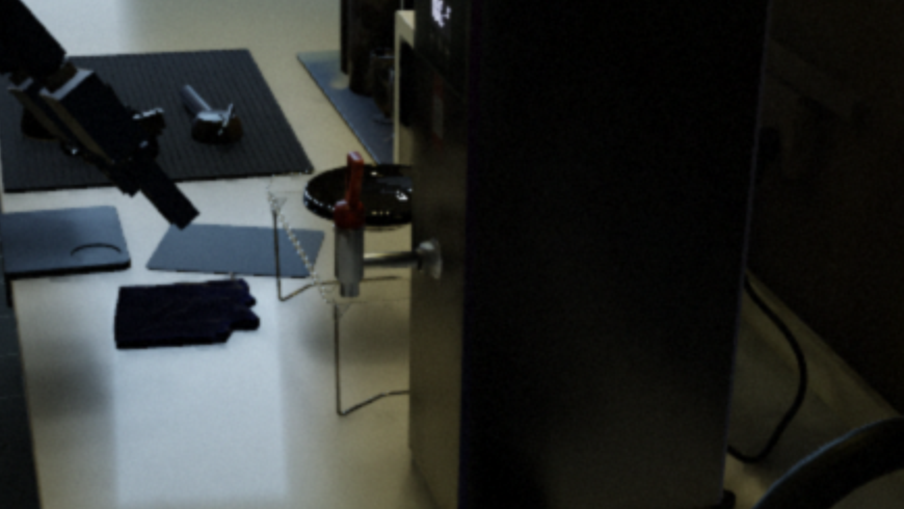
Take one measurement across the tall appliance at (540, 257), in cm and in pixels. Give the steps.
Actual size ≈ 36.0 cm
Endpoints: (334, 242), (746, 273)
Apparent size = √((746 - 334)² + (273 - 242)²) = 413 px
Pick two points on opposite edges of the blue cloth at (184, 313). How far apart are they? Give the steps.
Actual size ≈ 16.2 cm
Endpoints: (114, 322), (255, 304)
Apparent size = √((255 - 114)² + (322 - 304)²) = 142 px
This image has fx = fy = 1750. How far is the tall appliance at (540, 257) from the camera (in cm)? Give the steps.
Depth = focal length · actual size / apparent size = 1750 · 36.0 / 413 = 152.5 cm
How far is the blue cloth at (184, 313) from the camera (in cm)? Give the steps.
Depth = focal length · actual size / apparent size = 1750 · 16.2 / 142 = 199.6 cm
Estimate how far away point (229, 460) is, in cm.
169.5
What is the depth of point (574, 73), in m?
1.41
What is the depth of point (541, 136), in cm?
142.2
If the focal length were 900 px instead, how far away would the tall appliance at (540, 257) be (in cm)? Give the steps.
Depth = focal length · actual size / apparent size = 900 · 36.0 / 413 = 78.5 cm
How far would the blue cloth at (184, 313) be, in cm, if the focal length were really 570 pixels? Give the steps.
Depth = focal length · actual size / apparent size = 570 · 16.2 / 142 = 65.0 cm
